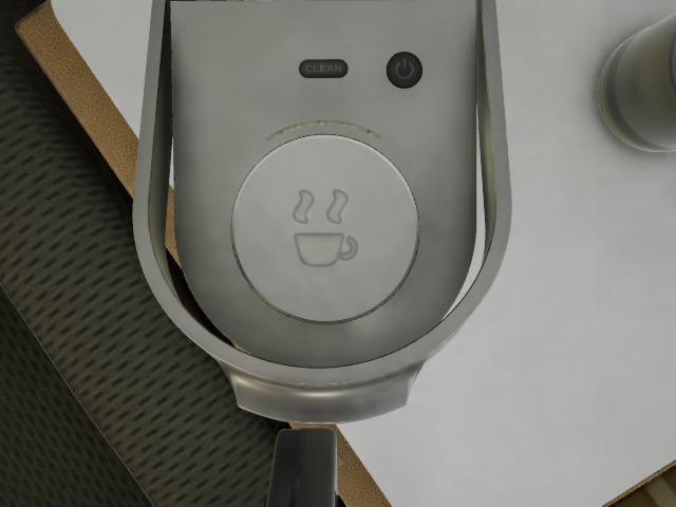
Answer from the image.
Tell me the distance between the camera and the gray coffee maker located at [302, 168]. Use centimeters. About 22.1 centimeters
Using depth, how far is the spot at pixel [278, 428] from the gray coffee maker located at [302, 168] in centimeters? About 65.1 centimeters
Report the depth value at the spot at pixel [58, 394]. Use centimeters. About 78.4 centimeters
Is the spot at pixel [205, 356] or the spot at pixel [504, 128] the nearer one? The spot at pixel [504, 128]
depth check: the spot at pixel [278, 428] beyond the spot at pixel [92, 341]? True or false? True
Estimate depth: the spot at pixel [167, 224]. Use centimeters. About 57.1 centimeters
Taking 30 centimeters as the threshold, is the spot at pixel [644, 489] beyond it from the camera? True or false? True
